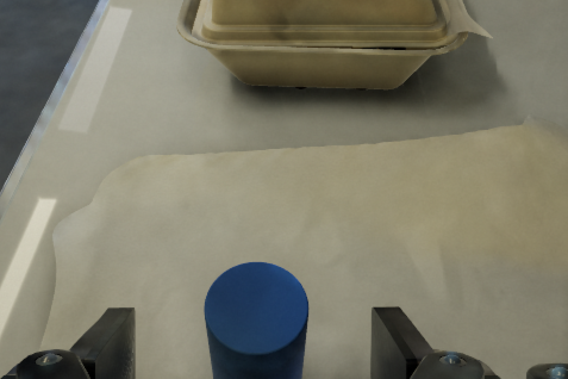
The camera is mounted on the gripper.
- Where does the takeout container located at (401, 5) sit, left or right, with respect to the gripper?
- right
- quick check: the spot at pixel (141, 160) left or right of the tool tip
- The answer is left.
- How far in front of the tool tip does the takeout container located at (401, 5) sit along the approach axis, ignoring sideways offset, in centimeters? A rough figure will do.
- Roughly 12 cm ahead of the tips.
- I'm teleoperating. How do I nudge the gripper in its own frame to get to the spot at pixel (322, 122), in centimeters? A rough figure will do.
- The gripper should go 3 cm right, 6 cm up and 14 cm forward.
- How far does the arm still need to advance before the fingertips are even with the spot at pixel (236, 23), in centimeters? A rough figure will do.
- Looks like 13 cm.
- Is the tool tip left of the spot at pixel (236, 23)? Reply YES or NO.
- NO
